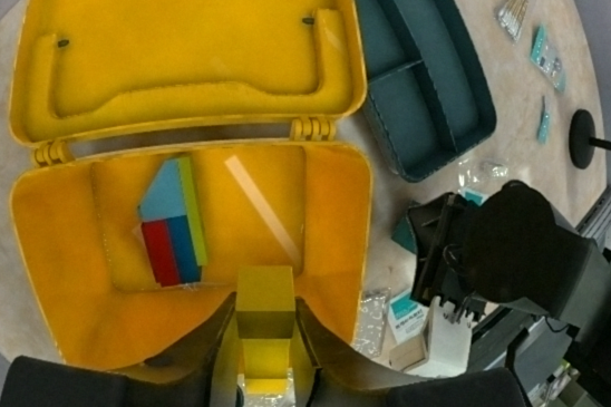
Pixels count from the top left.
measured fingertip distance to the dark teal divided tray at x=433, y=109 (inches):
11
